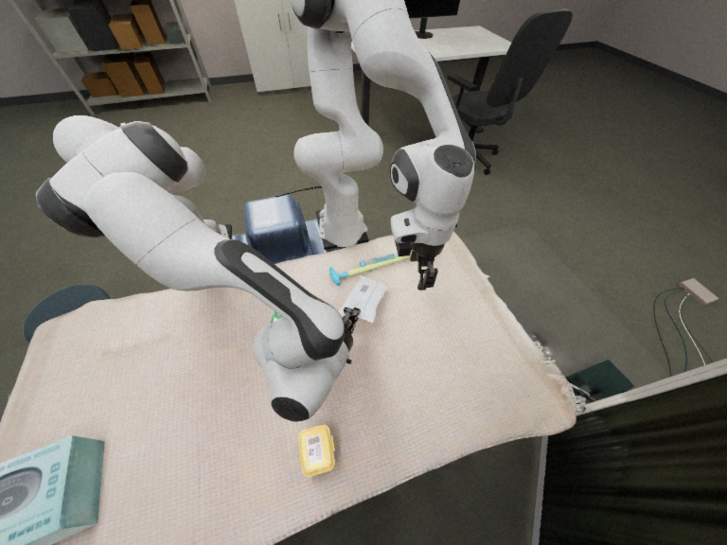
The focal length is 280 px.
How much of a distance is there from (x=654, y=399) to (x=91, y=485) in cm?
145.5

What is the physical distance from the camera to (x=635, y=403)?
2.940 feet

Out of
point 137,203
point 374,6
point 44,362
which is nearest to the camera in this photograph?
point 137,203

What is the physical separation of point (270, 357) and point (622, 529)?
1069 mm

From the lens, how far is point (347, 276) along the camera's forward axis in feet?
3.175

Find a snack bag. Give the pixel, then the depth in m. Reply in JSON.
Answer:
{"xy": [371, 294], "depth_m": 0.850}

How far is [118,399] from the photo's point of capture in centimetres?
73.2

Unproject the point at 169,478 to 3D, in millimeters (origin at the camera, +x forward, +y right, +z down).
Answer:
(638, -434, 462)

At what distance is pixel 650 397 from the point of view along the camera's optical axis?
0.852 metres

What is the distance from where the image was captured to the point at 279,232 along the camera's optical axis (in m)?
1.084

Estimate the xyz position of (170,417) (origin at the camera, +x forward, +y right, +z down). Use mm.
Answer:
(710, -481, 363)

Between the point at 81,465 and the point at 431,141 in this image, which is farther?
the point at 81,465

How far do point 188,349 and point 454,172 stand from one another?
2.729 ft

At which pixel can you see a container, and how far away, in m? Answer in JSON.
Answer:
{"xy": [312, 438], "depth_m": 0.623}

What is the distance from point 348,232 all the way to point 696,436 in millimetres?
1065

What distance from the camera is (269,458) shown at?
0.664 m

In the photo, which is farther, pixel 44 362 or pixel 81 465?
pixel 44 362

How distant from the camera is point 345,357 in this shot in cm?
60.3

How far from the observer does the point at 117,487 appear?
626mm
